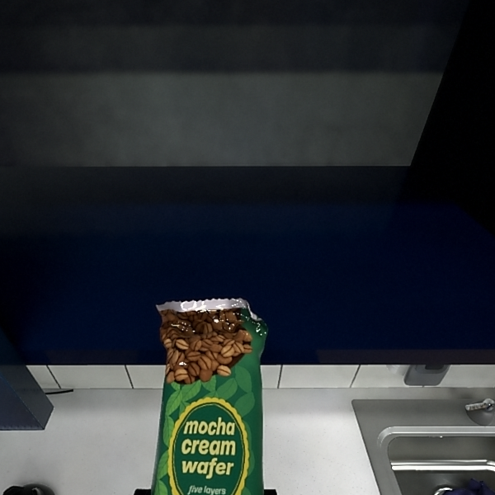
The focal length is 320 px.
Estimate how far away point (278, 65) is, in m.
0.396
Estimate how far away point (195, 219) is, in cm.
35.5
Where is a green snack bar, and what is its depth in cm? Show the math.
Position in the image: (213, 395)
Edges: (157, 439), (262, 442)
Size in the image = √((262 - 157)² + (442 - 439)²) = 105 px
Physical size ≈ 3.9 cm
Depth = focal length × physical size / size in the image = 320 × 3.9 / 105 = 11.9 cm
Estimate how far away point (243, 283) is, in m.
0.271
